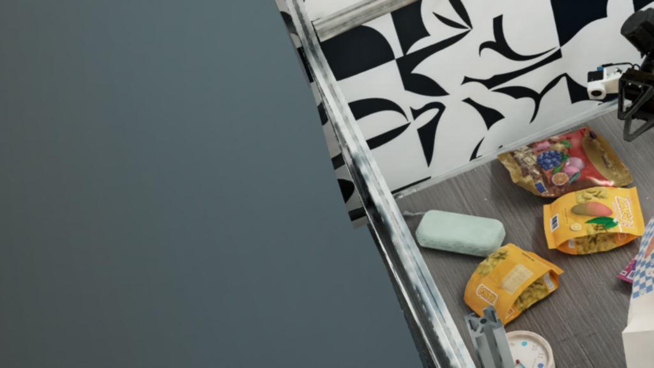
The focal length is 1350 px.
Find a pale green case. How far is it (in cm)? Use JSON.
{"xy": [445, 225], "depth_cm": 262.8}
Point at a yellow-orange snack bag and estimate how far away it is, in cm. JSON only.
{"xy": [619, 209], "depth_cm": 251.7}
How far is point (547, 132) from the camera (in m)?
2.843
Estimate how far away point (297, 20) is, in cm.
246.6
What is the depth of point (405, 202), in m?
2.754
